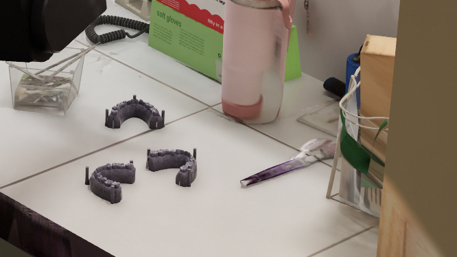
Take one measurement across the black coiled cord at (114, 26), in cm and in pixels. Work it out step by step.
Actual size ≈ 9.8 cm
Edge pixels: (85, 32), (143, 21)
Size in pixels = √((143 − 85)² + (32 − 21)²) = 59 px
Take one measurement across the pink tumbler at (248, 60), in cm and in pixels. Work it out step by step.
Actual size ≈ 9.1 cm
Edge pixels: (222, 60), (286, 62)
Size in pixels = √((286 − 222)² + (62 − 60)²) = 64 px
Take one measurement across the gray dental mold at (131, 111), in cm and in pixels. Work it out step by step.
Actual size ≈ 8.4 cm
Edge pixels: (105, 111), (164, 112)
Size in pixels = √((164 − 105)² + (112 − 111)²) = 59 px
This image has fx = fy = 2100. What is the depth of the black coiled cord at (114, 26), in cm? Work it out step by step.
Depth = focal length × actual size ÷ size in pixels = 2100 × 9.8 ÷ 59 = 348.8 cm
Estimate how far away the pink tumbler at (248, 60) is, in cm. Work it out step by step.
Depth = focal length × actual size ÷ size in pixels = 2100 × 9.1 ÷ 64 = 298.6 cm
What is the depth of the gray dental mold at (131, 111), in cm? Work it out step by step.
Depth = focal length × actual size ÷ size in pixels = 2100 × 8.4 ÷ 59 = 299.0 cm
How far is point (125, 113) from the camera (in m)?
3.02
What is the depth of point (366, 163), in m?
2.69
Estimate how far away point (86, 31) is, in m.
3.27
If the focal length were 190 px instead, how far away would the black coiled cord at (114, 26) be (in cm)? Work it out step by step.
Depth = focal length × actual size ÷ size in pixels = 190 × 9.8 ÷ 59 = 31.6 cm
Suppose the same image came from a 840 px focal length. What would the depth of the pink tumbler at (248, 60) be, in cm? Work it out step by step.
Depth = focal length × actual size ÷ size in pixels = 840 × 9.1 ÷ 64 = 119.4 cm
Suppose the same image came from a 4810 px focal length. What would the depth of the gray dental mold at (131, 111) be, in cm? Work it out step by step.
Depth = focal length × actual size ÷ size in pixels = 4810 × 8.4 ÷ 59 = 684.8 cm
